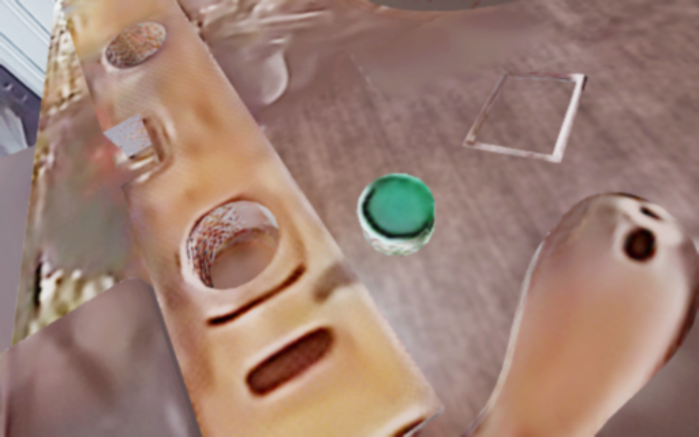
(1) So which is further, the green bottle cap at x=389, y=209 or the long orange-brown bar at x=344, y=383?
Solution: the green bottle cap
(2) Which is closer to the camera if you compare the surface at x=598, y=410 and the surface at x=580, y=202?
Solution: the surface at x=598, y=410
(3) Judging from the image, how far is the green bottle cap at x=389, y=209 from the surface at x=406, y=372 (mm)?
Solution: 57 millimeters
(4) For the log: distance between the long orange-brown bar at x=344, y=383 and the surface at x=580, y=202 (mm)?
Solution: 91 millimeters
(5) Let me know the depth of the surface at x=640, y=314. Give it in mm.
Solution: 108 millimeters
